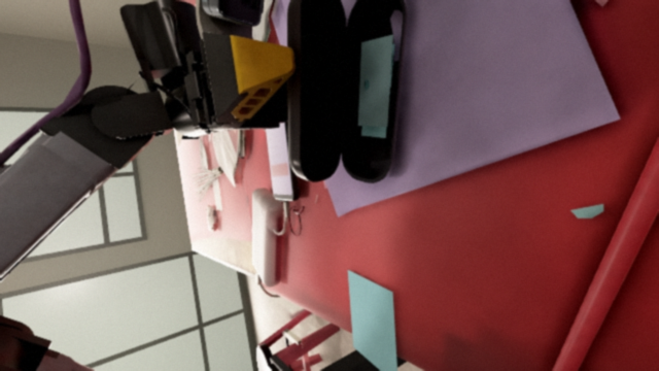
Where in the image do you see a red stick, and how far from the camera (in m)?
(600, 287), 0.113 m

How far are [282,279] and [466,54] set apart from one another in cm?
41.2

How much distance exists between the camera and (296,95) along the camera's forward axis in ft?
0.59

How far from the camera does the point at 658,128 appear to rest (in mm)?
101

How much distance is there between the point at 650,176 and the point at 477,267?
0.09 m

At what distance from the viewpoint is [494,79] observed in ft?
0.46

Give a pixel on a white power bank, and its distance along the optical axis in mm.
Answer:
[272,257], 420 mm

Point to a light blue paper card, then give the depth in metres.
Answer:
[370,315], 0.259 metres

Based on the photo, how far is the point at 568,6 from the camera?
0.11 m

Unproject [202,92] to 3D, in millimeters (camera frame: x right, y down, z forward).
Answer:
(-97, -71, 208)

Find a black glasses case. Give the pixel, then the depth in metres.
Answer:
(314, 98), 0.216 metres

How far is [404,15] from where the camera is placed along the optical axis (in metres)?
0.17

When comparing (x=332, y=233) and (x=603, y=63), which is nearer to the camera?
(x=603, y=63)

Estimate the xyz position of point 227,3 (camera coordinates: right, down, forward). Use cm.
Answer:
(-8.0, -14.1, 21.1)

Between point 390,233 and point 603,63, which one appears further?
point 390,233

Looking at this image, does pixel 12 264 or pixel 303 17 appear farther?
pixel 12 264

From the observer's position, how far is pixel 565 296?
0.13m

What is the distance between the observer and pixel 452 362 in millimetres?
189

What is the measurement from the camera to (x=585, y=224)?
0.12 m

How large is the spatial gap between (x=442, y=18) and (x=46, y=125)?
0.986 feet

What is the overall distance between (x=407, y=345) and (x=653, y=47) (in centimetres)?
22.9
